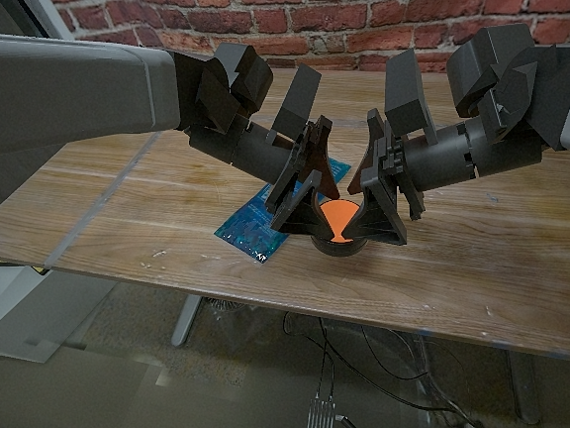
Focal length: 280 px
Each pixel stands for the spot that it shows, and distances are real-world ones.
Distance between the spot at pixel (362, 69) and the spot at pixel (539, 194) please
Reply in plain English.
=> They're about 60.0 cm apart.
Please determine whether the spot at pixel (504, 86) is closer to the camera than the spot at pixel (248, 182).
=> Yes.
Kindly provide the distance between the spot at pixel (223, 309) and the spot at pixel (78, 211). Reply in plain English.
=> Around 82.1 cm.
